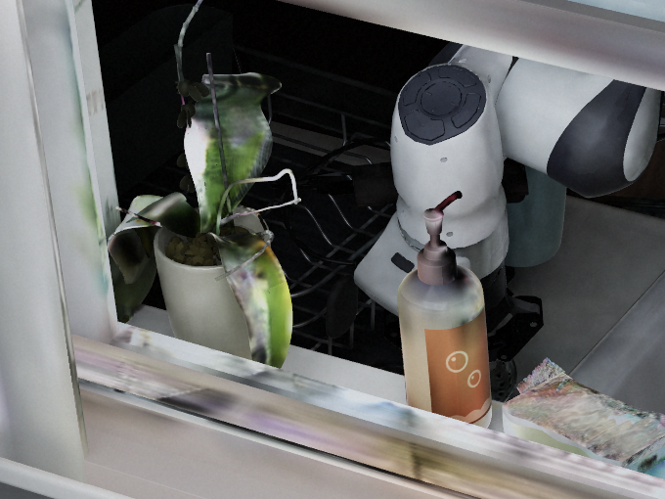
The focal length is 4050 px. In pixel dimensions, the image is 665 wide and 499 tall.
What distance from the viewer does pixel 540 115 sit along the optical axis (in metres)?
3.152

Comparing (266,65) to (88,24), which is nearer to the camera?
(88,24)

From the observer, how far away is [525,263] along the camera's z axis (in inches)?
138.69

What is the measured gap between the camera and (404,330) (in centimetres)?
288.5

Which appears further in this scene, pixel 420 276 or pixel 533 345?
pixel 533 345

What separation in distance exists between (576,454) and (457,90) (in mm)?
414

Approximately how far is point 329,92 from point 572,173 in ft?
1.823

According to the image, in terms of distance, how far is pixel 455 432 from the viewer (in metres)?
2.840

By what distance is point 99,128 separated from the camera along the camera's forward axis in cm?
299.5

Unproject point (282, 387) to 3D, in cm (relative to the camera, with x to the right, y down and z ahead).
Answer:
(-3.6, 9.9, 290.3)

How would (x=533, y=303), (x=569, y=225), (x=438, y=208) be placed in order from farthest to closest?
1. (x=569, y=225)
2. (x=533, y=303)
3. (x=438, y=208)

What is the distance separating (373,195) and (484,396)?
414mm

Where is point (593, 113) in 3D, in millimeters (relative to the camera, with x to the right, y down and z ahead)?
(201, -105, 3134)

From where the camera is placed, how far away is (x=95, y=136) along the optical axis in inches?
117.82

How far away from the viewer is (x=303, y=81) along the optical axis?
3680 mm

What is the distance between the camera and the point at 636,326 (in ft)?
11.333

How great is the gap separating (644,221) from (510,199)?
1.166ft

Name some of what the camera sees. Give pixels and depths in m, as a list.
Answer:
- orchid (207, 250): 2.974 m
- soap bottle (429, 349): 2.875 m
